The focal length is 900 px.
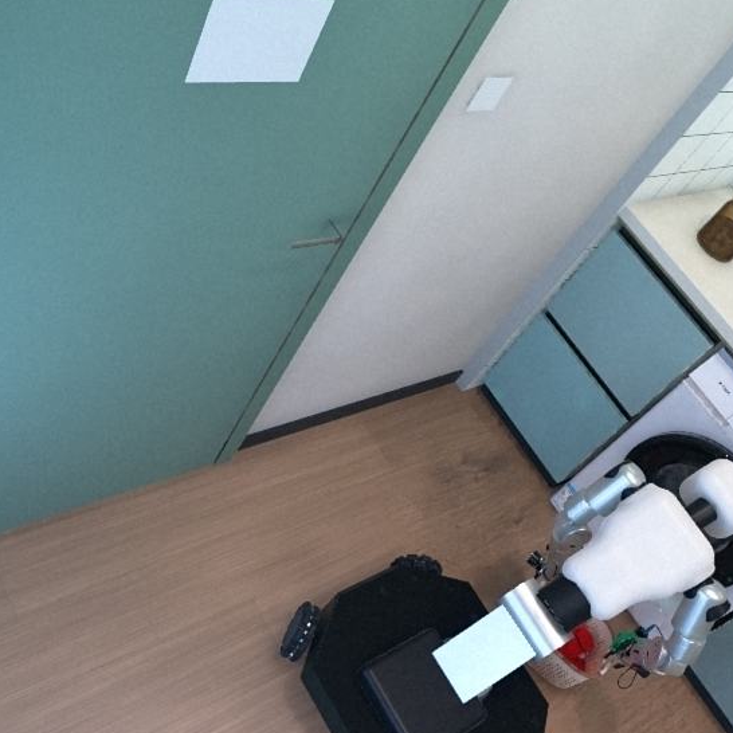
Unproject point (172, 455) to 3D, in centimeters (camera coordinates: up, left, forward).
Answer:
(-23.7, 51.4, 239.2)

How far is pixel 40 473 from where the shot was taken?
2.071 m

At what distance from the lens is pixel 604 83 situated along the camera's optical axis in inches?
82.32

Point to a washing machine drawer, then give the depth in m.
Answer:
(708,379), 2.559 m

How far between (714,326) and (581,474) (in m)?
0.697

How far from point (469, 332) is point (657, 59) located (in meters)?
1.077

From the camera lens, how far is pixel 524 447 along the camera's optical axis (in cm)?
319.4

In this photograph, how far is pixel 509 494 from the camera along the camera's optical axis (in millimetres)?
3036

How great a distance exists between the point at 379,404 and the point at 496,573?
0.664 metres

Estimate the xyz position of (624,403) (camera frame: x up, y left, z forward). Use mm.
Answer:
(-114, -795, 2788)

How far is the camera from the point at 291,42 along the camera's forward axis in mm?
1382

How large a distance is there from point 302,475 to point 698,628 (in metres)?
1.167

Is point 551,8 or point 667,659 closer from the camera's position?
point 551,8

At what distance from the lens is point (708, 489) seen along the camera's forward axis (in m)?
2.249

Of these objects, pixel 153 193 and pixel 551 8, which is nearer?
pixel 153 193

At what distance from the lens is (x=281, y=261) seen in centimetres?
188.8

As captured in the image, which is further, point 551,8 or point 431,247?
point 431,247

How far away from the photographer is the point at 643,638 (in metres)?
2.444
